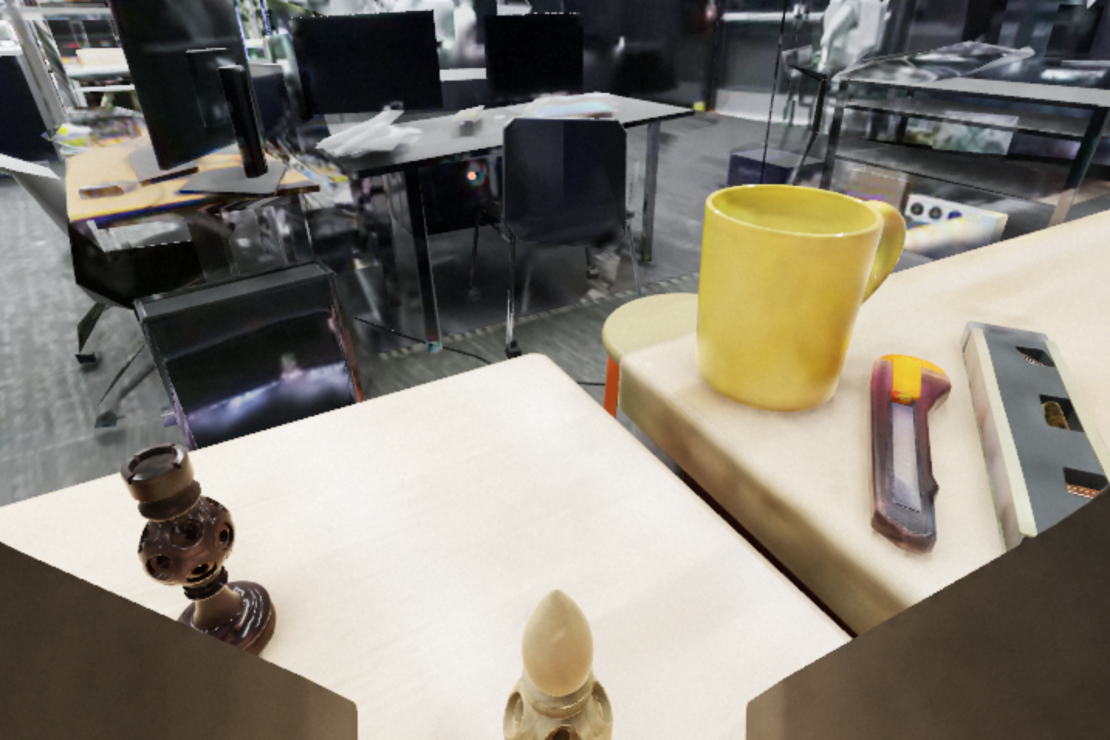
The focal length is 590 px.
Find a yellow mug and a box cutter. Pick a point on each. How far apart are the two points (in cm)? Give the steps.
Yellow mug: pixel (807, 285), depth ≈ 27.6 cm
Box cutter: pixel (900, 406), depth ≈ 29.9 cm
Offset across the image ≈ 8.1 cm
Depth offset = 29.9 − 27.6 = 2.3 cm
Straight-line distance = √(offset across the image² + depth offset²) = √(8.1² + 2.3²) = 8.4 cm
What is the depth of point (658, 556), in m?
0.234
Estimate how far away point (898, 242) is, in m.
0.338
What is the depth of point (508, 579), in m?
0.224
